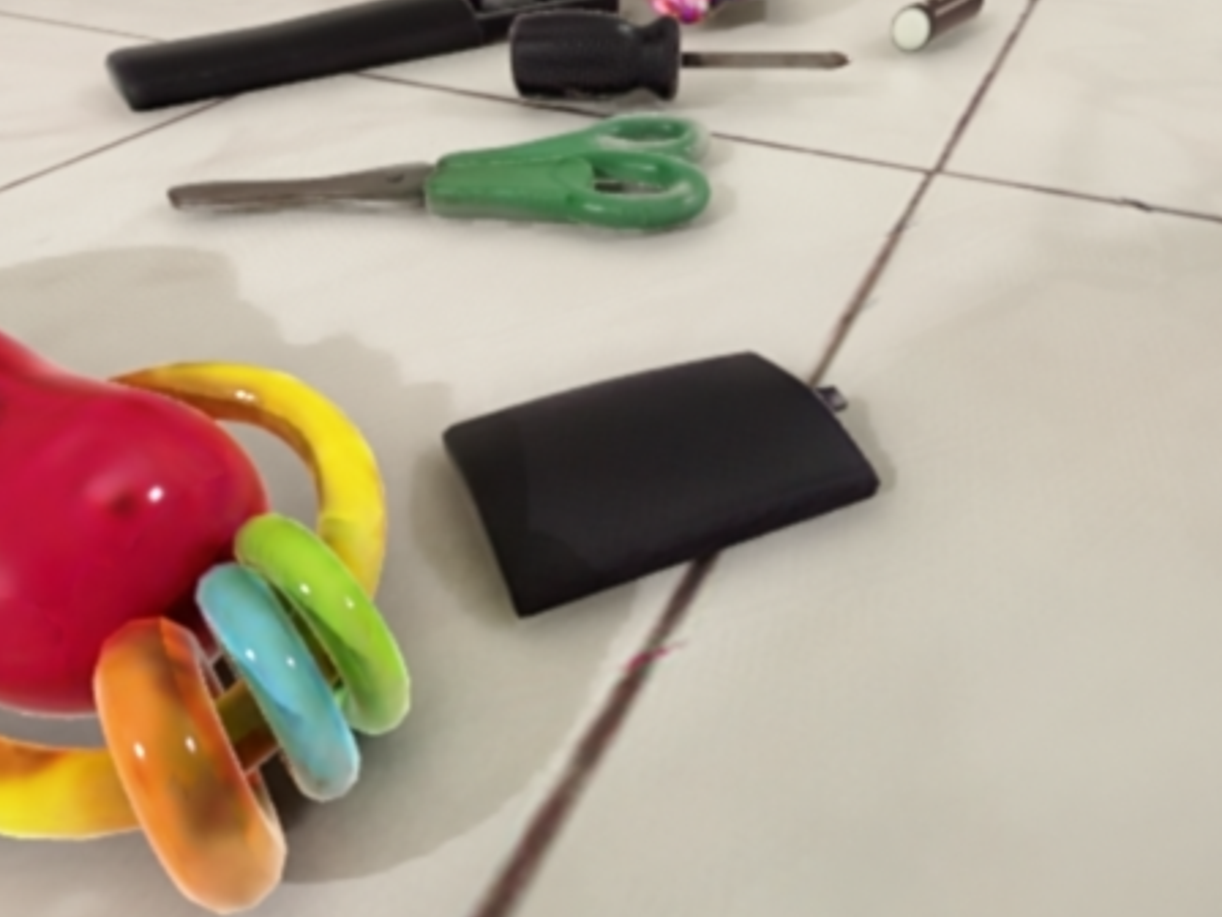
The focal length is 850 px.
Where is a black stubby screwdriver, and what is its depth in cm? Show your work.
Position in the image: (650, 61)
Opposite edges: (510, 57), (853, 57)
Size in the image = 853 - 510 = 343 px
True size ~ 9.8 cm
Depth = focal length * true size / size in the image = 850 * 9.8 / 343 = 24.3 cm
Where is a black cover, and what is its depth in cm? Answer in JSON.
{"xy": [631, 470], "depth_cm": 11.8}
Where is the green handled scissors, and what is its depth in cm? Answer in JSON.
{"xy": [535, 165], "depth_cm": 19.8}
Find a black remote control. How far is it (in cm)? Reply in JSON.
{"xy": [140, 75], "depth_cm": 24.5}
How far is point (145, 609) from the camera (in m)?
0.08
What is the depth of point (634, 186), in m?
0.21
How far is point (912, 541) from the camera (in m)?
0.12
